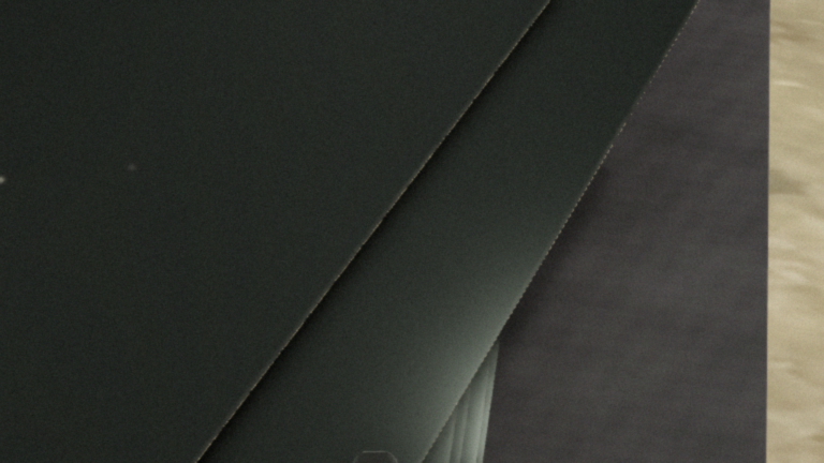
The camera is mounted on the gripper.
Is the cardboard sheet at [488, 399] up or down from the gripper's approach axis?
Down.
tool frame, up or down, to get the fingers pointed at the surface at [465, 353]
Down.
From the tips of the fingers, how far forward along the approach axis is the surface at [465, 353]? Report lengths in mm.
51 millimetres.
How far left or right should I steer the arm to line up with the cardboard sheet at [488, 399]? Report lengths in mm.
Right 22 millimetres.
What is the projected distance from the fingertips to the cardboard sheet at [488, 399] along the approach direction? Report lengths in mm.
48 millimetres.
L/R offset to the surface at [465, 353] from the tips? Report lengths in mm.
Right 17 millimetres.
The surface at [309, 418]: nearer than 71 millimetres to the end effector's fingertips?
Yes.
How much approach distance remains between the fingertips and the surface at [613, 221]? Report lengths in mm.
180 millimetres.
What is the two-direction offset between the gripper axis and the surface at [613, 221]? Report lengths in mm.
Right 82 millimetres, down 49 millimetres.
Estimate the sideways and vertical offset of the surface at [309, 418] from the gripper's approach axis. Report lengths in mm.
Left 12 millimetres, down 21 millimetres.
